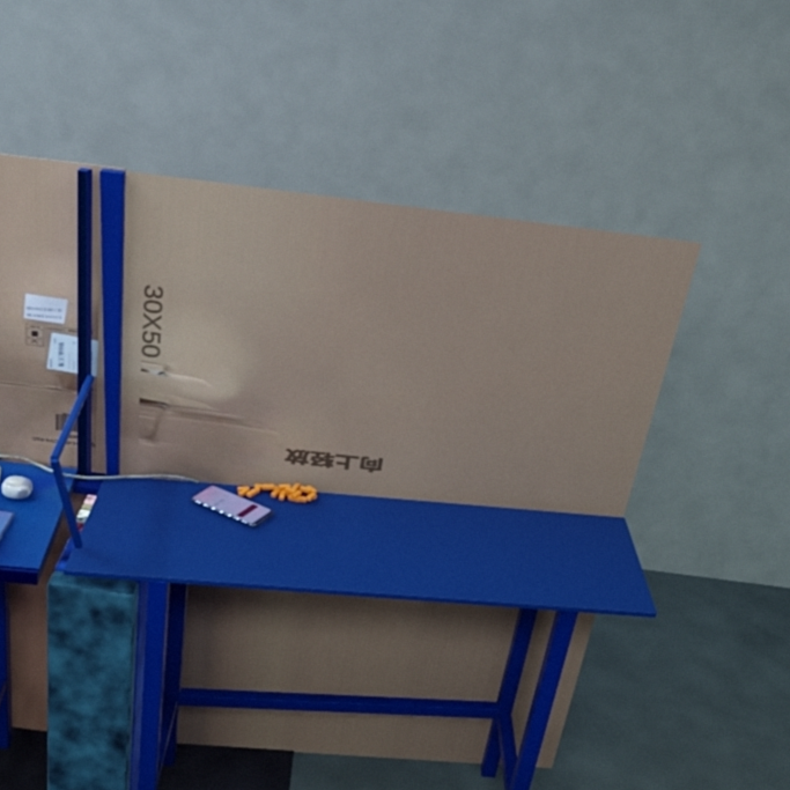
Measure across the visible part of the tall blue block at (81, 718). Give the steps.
True size ≈ 16.2 cm
Opposite edges: (47, 717), (132, 721)
Size in pixels = sqrt((132 - 47)^2 + (721 - 717)^2) = 85 px
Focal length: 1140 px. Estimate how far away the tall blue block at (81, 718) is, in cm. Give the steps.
Depth = focal length * true size / size in pixels = 1140 * 16.2 / 85 = 217.3 cm
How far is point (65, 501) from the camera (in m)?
2.003
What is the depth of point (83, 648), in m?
2.129
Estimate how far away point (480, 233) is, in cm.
218.2
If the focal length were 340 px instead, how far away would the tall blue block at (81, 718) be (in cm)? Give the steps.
Depth = focal length * true size / size in pixels = 340 * 16.2 / 85 = 64.8 cm
